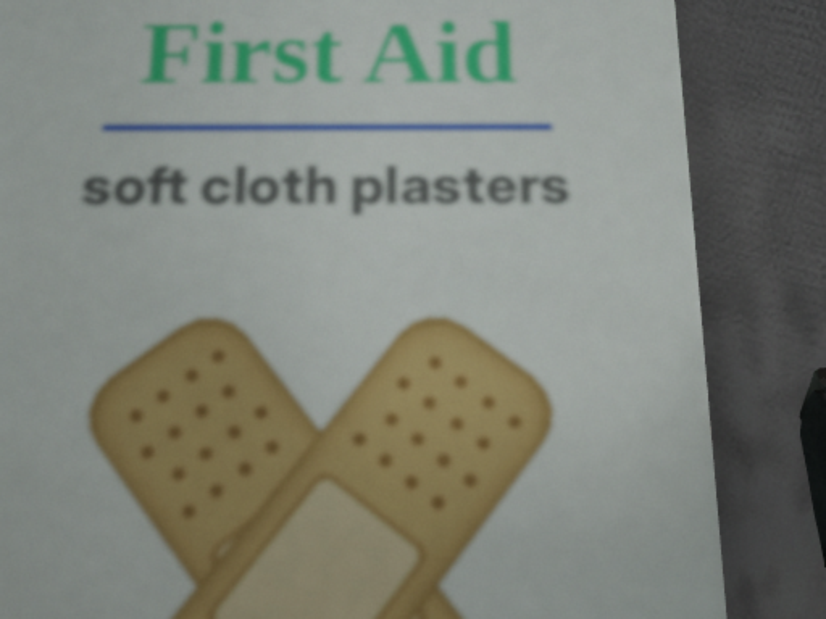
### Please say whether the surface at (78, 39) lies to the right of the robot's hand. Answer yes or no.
no

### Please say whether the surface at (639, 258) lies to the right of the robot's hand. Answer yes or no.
yes

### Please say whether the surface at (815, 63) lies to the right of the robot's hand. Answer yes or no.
yes

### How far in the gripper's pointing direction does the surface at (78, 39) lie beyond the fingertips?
2.5 centimetres forward.

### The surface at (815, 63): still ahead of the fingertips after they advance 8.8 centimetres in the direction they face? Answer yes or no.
no

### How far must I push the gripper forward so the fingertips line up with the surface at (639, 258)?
0.8 centimetres or so.

